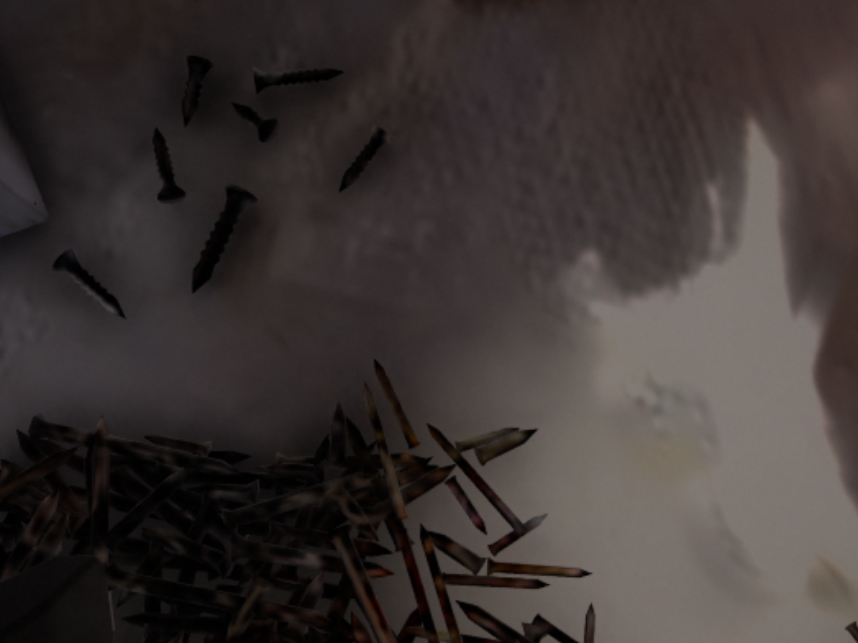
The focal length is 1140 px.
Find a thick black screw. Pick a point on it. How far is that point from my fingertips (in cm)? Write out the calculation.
Where the fingertips would meet: at (565, 601), depth ≈ 10.9 cm
Thick black screw: at (245, 200), depth ≈ 21.0 cm
Ahead = object depth − fingertip depth = 21.0 − 10.9 = 10.1 cm
Right of the fingertips ≈ -5.1 cm
Down from the fingertips ≈ -5.6 cm
Distance = √(ahead² + right² + down²) = √(10.1² + (-5.1)² + (-5.6)²) = 12.6 cm
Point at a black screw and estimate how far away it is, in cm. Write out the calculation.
Position in the image: (79, 274)
Opposite edges: (59, 256), (117, 301)
Size in the image = √((117 − 59)² + (301 − 256)²) = 73 px
Real size ≈ 1.3 cm
Distance from the camera = focal length × real size ÷ size in the image = 1140 × 1.3 ÷ 73 = 20.3 cm
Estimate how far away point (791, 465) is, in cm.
20.6
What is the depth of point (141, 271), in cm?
21.2
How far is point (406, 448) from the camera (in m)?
0.205
